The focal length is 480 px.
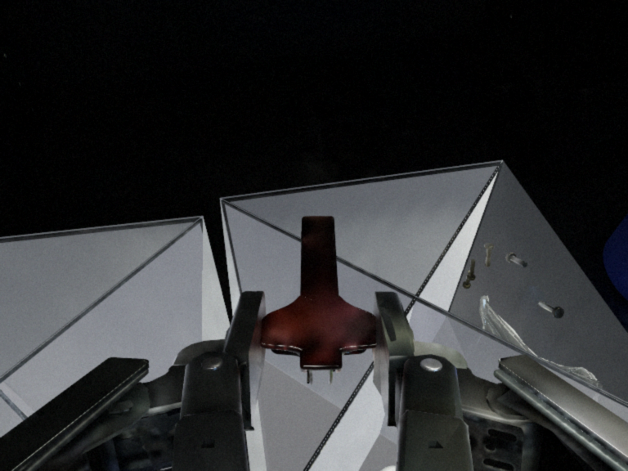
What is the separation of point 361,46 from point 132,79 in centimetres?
30.2

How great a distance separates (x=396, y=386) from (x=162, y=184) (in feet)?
1.342

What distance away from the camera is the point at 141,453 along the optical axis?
0.103 m

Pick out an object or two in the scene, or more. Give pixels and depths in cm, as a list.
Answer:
- dark red staple remover [318,347]: 14.1 cm

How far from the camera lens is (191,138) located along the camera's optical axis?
20.67 inches

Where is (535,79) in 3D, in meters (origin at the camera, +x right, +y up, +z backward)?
(0.205, 0.144, -0.447)

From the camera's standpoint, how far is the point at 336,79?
51.8 cm

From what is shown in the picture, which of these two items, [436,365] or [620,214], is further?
[620,214]

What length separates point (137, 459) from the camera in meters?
0.103

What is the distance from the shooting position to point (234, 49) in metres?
0.612

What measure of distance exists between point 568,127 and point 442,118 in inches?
5.70

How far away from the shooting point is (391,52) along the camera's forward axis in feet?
2.125

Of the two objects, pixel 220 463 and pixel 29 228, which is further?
pixel 29 228

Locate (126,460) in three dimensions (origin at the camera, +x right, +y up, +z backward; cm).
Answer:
(-4.0, -4.8, -10.2)

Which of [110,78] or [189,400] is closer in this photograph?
[189,400]

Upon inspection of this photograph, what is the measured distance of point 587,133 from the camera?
0.453 metres

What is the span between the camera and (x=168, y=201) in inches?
18.14

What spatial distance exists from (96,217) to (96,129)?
5.51 inches
